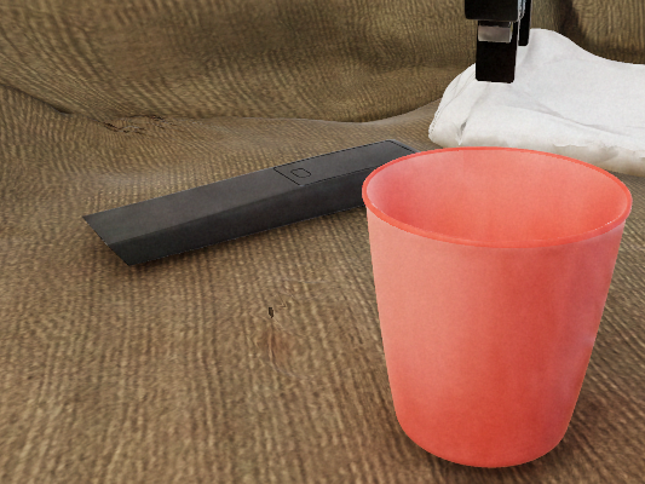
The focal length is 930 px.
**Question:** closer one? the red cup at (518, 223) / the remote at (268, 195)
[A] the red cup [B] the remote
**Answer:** [A] the red cup

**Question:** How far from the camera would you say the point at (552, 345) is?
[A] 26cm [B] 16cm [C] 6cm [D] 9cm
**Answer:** [A] 26cm

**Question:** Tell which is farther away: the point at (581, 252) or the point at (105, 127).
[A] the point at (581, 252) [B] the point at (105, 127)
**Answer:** [B] the point at (105, 127)

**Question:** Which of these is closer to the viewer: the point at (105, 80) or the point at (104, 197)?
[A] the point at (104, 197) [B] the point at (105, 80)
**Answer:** [A] the point at (104, 197)

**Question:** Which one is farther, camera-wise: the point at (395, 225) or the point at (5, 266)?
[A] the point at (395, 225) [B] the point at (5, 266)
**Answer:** [B] the point at (5, 266)

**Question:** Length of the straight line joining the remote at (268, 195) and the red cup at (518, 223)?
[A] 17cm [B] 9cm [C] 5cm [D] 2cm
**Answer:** [A] 17cm

